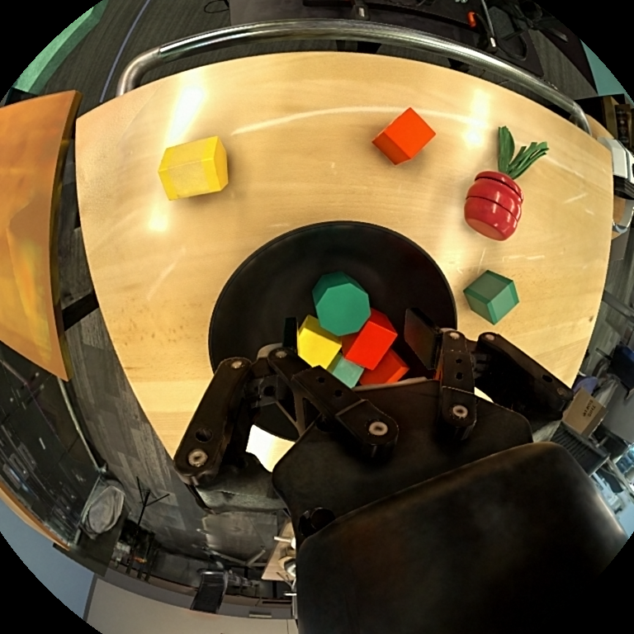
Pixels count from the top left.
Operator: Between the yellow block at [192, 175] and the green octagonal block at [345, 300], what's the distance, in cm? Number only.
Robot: 13.4
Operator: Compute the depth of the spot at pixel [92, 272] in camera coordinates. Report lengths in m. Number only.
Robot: 0.186
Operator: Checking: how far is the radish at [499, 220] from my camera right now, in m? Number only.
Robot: 0.158
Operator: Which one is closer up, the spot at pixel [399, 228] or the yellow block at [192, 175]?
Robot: yellow block at [192, 175]
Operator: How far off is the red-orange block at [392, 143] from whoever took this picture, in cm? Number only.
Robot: 15.0
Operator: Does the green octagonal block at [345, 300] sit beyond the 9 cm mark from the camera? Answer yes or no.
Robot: Yes
